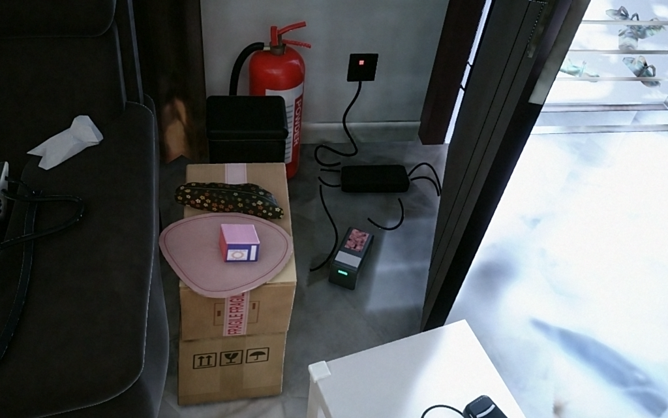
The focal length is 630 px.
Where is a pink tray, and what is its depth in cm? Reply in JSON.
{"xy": [188, 253], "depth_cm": 123.8}
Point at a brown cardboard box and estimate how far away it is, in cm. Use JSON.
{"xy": [203, 360], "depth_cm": 138.2}
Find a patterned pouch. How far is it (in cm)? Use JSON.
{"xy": [212, 197], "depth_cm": 130.3}
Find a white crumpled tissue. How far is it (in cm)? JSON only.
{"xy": [75, 134], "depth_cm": 122.5}
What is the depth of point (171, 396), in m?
1.503
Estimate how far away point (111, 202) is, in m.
1.127
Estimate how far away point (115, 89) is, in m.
1.272
